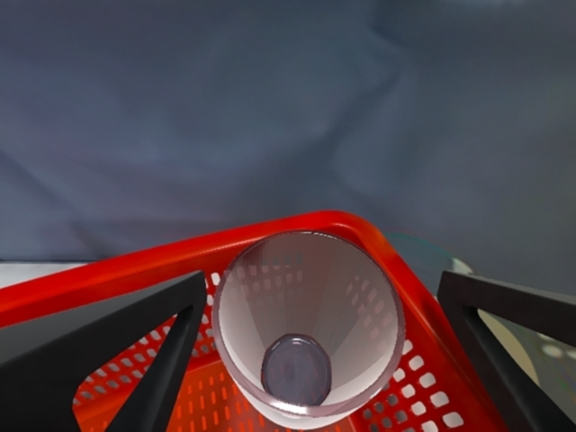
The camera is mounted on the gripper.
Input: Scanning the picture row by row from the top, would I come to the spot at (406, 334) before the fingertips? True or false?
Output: False.
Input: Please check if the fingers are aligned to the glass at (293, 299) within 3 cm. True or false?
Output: False.
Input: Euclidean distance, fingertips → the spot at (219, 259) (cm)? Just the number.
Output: 6.7
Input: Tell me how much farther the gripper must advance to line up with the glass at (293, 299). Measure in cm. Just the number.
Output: 4.9
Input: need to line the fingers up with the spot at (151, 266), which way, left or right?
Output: left
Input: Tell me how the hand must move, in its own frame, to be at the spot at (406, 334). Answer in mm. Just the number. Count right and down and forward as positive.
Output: [43, 33, 6]
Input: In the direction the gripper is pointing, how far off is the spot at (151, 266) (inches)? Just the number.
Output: 1.0
